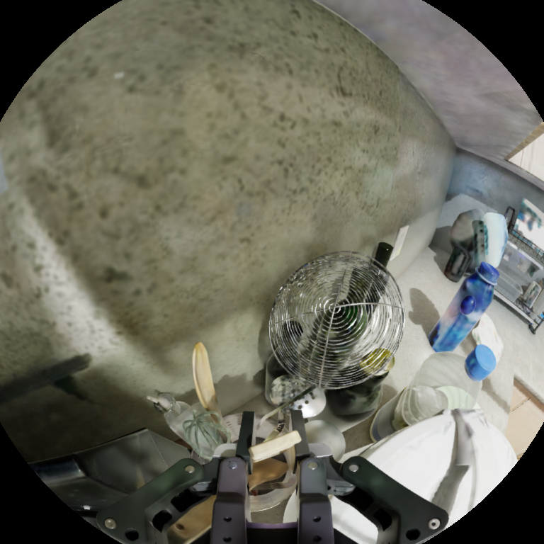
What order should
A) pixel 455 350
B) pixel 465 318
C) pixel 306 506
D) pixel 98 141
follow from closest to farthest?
pixel 306 506 → pixel 98 141 → pixel 465 318 → pixel 455 350

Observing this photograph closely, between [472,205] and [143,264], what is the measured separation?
133.1cm

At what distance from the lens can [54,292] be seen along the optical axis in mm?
89

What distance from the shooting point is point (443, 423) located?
12.3cm

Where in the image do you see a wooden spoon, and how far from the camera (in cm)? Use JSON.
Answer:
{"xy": [207, 384], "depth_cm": 19.6}

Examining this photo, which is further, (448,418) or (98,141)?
(448,418)

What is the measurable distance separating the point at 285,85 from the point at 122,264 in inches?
7.01

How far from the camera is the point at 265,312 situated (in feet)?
0.821

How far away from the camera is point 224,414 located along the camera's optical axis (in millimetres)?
340

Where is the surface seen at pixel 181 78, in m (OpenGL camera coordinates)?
(-0.053, 0.114, -0.081)

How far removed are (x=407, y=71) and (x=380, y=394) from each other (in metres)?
0.478

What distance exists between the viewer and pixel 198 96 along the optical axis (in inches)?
3.73

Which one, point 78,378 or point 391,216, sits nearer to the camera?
point 78,378

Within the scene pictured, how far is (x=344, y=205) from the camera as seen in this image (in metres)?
0.248

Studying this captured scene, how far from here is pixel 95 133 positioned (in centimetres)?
7.0

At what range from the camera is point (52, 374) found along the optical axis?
10.0cm

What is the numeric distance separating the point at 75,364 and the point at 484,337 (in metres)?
0.925

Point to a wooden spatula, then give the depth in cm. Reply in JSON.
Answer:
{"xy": [282, 444], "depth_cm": 7.7}

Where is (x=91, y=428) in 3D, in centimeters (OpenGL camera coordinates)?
(-22.7, -19.7, -14.8)
